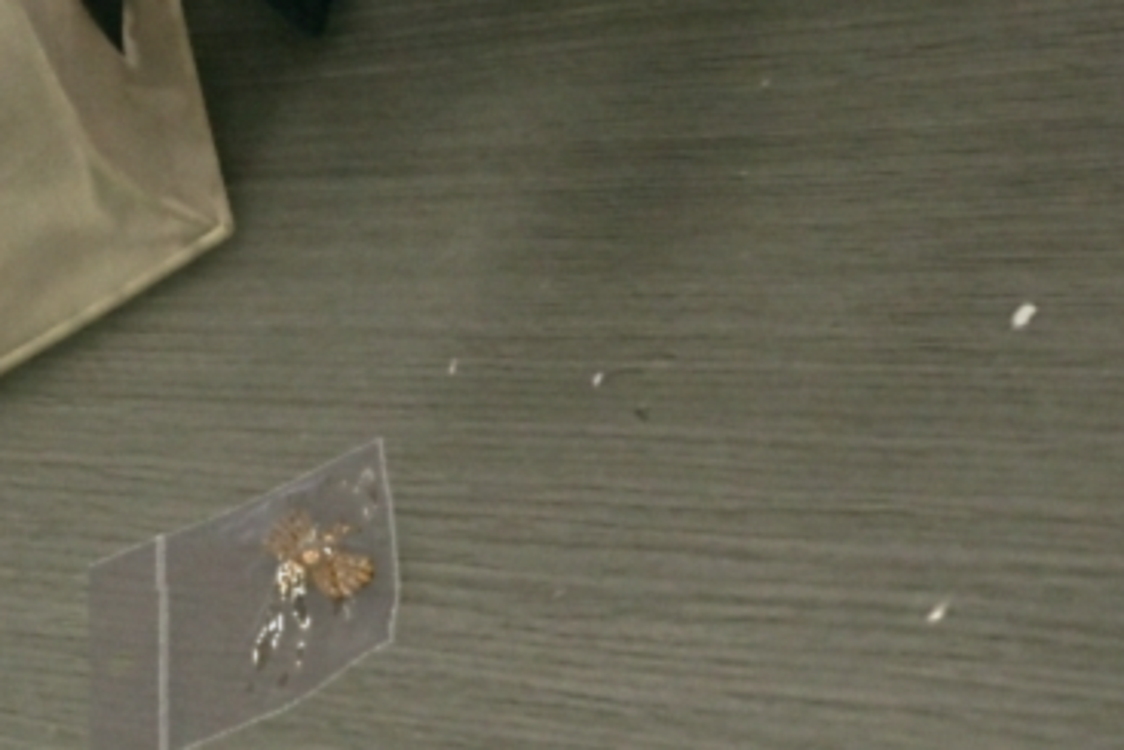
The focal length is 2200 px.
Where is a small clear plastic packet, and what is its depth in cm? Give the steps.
Position in the image: (218, 668)
Endpoints: (89, 680), (394, 546)
Span in pixels = √((394 − 89)² + (680 − 546)²) = 333 px
Real span ≈ 6.5 cm
Depth = focal length × real span / span in pixels = 2200 × 6.5 / 333 = 42.9 cm
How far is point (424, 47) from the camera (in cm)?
50.2
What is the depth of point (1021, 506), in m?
0.35
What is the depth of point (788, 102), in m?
0.44
